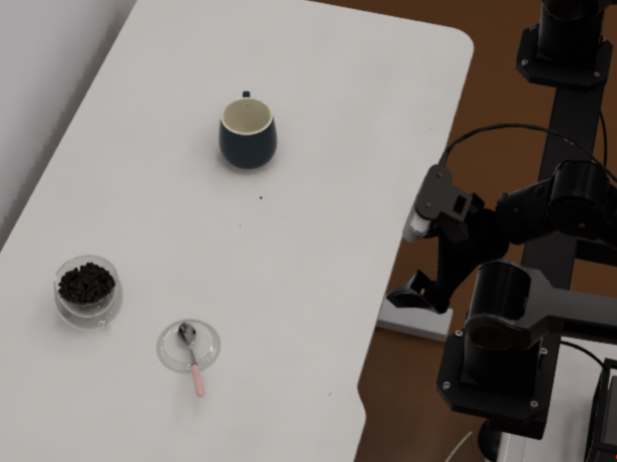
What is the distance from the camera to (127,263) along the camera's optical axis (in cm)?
201.9

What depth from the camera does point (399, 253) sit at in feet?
9.796

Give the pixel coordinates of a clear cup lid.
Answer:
(205,352)

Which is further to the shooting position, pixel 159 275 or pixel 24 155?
pixel 24 155

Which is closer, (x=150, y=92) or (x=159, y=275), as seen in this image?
(x=159, y=275)

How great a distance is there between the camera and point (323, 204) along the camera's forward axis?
2.091 m

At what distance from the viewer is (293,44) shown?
2.319m

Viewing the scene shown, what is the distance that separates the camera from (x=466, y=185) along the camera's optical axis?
3.111 metres

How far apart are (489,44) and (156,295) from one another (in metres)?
1.682

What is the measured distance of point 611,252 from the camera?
183.4cm

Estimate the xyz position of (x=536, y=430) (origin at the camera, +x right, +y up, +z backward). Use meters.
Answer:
(0.281, -0.247, -1.667)

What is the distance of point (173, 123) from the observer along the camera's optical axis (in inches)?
86.62

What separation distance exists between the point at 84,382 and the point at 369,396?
977 mm

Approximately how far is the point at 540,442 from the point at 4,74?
3.504 ft

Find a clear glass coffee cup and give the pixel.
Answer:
(95, 313)

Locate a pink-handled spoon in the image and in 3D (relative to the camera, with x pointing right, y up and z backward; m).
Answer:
(183, 334), at (-0.179, -0.147, -1.930)

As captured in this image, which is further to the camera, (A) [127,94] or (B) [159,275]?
(A) [127,94]

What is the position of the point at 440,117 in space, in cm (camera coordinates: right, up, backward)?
(21.7, 18.6, -220.9)

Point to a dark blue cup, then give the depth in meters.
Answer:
[247, 138], 2.072 meters

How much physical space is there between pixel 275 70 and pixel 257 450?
73.1cm

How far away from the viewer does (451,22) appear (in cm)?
346.3
